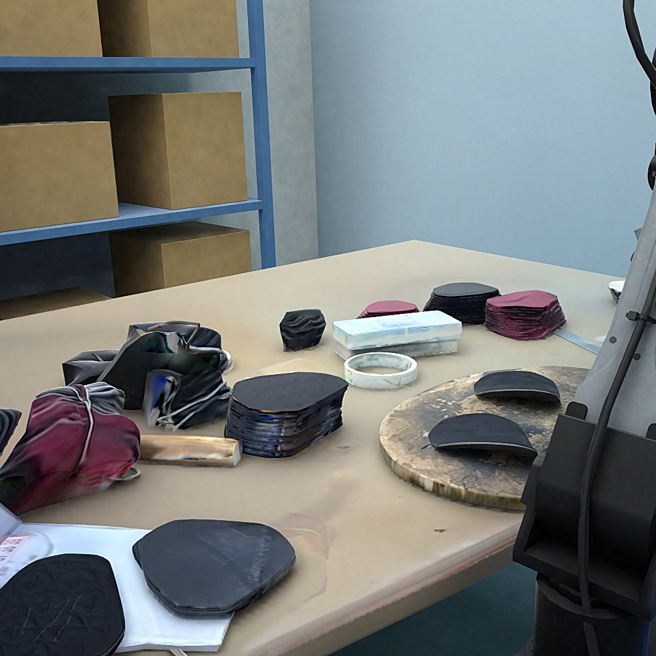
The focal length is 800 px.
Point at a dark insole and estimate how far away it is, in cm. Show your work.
Pixel: (514, 437)
Endpoints: (433, 427), (527, 436)
Size in pixels = √((527 - 433)² + (436 - 427)²) = 94 px
Physical size ≈ 9.1 cm
Depth = focal length · physical size / size in pixels = 800 · 9.1 / 94 = 77.4 cm
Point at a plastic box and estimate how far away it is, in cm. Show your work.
Pixel: (434, 341)
Endpoints: (335, 342), (461, 330)
Size in pixels = √((461 - 335)² + (342 - 330)²) = 127 px
Physical size ≈ 17.1 cm
Depth = focal length · physical size / size in pixels = 800 · 17.1 / 127 = 107.7 cm
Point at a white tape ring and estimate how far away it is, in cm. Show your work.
Pixel: (377, 378)
Endpoints: (344, 370), (416, 370)
Size in pixels = 416 - 344 = 72 px
Physical size ≈ 8.7 cm
Depth = focal length · physical size / size in pixels = 800 · 8.7 / 72 = 96.7 cm
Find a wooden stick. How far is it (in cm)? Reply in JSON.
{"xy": [167, 447], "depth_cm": 77.7}
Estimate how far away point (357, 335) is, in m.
1.03
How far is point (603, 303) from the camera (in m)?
1.31
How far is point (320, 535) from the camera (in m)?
0.64
